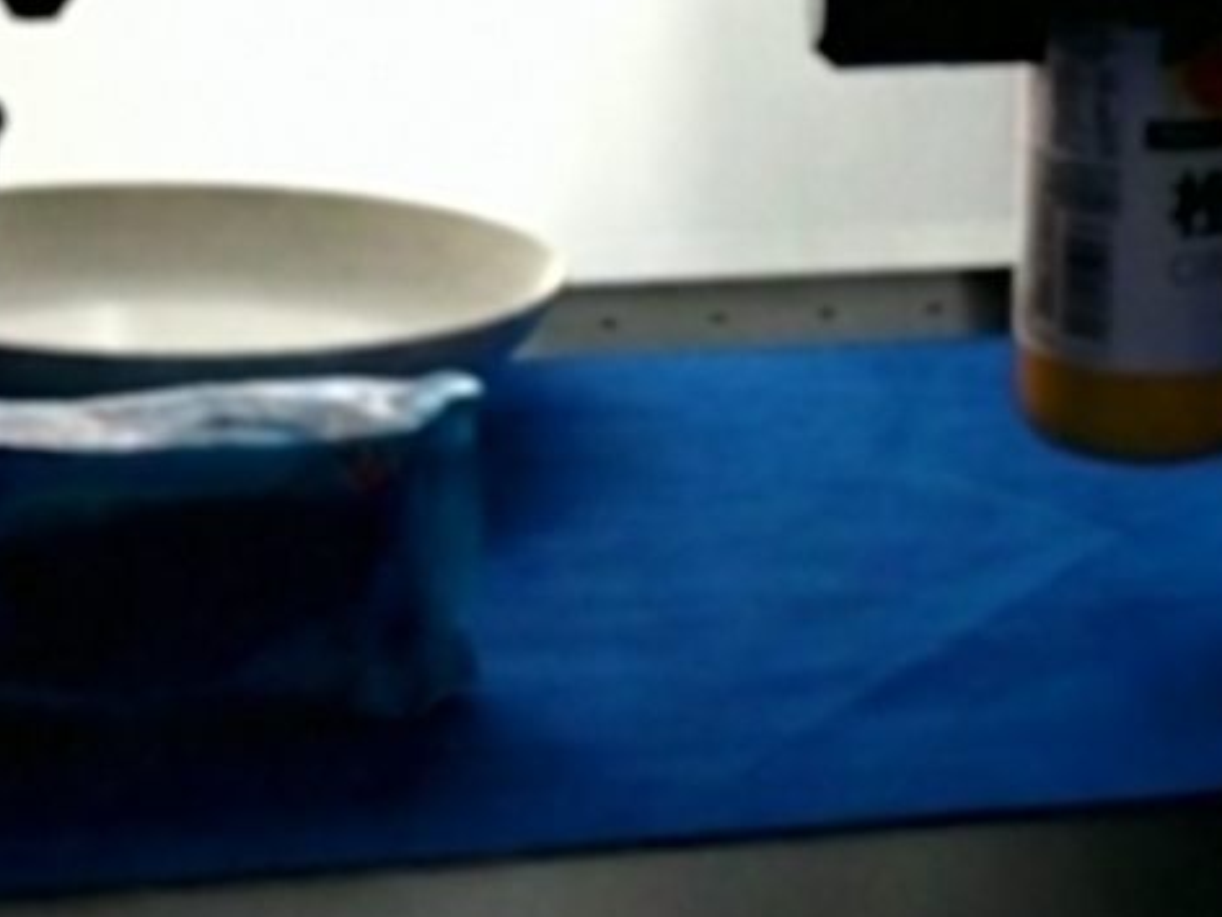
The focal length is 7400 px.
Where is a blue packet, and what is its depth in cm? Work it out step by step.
Position in the image: (301, 537)
Edge pixels: (201, 391), (214, 724)
Apparent span = √((214 − 201)² + (724 − 391)²) = 333 px
True span ≈ 7.7 cm
Distance from the camera = focal length × true span ÷ apparent span = 7400 × 7.7 ÷ 333 = 171.1 cm
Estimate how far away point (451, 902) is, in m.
1.605
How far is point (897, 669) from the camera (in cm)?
174.7
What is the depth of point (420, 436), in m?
1.692
